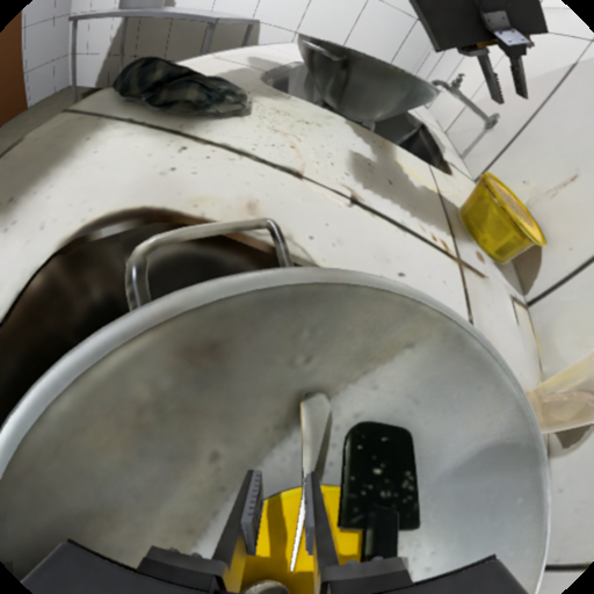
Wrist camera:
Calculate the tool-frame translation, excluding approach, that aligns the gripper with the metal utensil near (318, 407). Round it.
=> 2 centimetres to the right and 3 centimetres up in the gripper frame.
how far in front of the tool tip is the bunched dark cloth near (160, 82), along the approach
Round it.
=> About 8 centimetres, forward only.
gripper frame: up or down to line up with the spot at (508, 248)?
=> To aim directly at the spot at (508, 248), the end effector must shift, in its own frame, up.
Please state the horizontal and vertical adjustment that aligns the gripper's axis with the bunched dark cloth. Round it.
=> Translate 13 centimetres to the left and 32 centimetres up.
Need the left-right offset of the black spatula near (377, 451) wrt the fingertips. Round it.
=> Maybe 6 centimetres to the right.
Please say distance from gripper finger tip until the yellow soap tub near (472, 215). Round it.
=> 35 centimetres.
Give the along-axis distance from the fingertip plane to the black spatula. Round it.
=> Around 4 centimetres to go.
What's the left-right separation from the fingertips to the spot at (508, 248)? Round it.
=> Should be 27 centimetres to the right.
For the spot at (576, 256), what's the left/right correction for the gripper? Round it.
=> I'd say 36 centimetres to the right.
